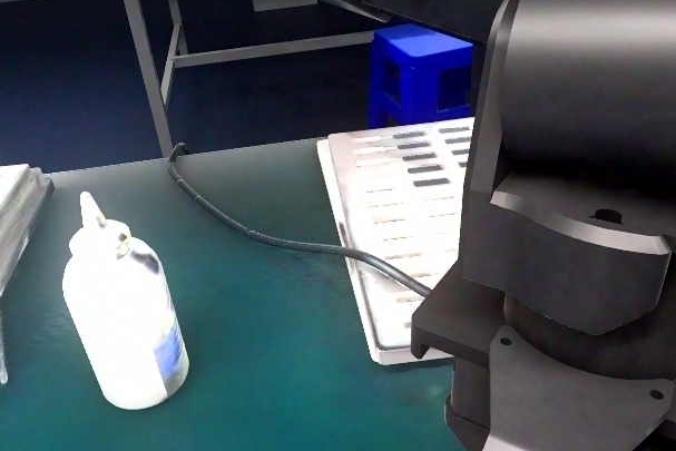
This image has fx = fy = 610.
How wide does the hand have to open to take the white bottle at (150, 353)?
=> 46 mm
